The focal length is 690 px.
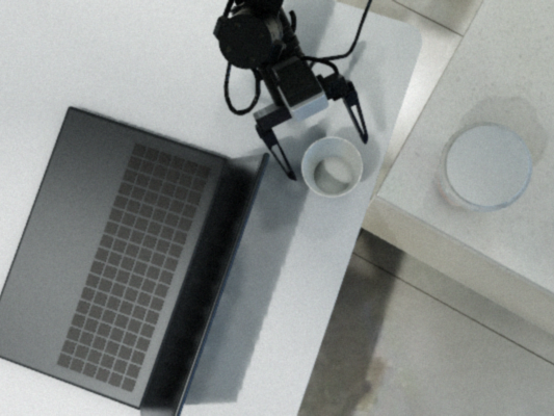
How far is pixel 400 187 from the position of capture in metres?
0.841

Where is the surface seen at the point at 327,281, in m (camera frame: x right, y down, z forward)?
(0.069, 0.100, 0.934)

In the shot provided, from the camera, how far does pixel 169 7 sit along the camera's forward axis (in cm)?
98.3

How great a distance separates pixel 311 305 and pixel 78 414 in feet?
1.164

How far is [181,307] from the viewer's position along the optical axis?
2.893ft

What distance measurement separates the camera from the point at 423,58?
1.697 m

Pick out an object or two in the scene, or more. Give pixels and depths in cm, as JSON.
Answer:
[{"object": "white cup", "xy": [336, 155], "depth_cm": 93.4}, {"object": "laptop", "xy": [113, 211], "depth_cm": 94.7}]

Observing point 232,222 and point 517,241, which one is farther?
point 517,241

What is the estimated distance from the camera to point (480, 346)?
1.634m

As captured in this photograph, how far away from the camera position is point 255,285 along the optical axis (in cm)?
94.3

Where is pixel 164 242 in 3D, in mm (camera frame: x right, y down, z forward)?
(-153, 47, 938)

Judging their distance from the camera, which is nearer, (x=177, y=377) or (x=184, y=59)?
(x=177, y=377)

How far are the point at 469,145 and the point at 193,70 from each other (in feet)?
1.445

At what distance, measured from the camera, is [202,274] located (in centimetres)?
82.0

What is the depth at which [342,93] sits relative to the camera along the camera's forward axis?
0.809 metres

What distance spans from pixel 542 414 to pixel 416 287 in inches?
16.34

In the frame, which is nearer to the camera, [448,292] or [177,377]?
[177,377]

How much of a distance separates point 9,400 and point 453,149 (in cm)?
69.5
